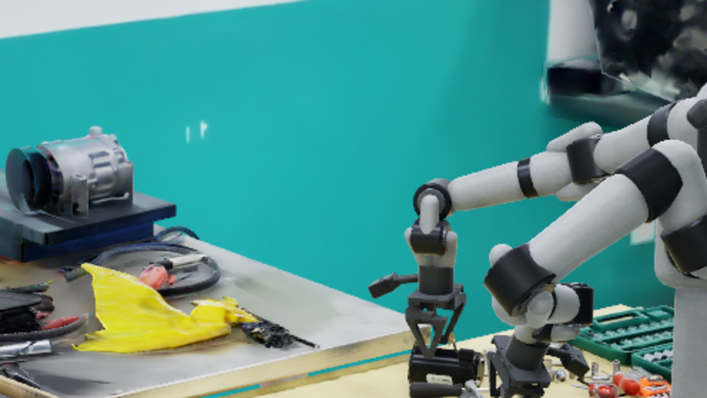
**Question:** Please, the length of the compressor? Use m.
**Answer:** The longest side of the compressor is approximately 0.23m.

**Question:** Planning a pinch grasp: is the compressor narrower than the 0.09m finger gap? Yes or no?
**Answer:** no

**Question:** What distance separates the yellow cloth near <136, 308> from the compressor near <42, 184>? Use m.
**Answer:** The Euclidean distance from the yellow cloth near <136, 308> to the compressor near <42, 184> measures 0.47m.

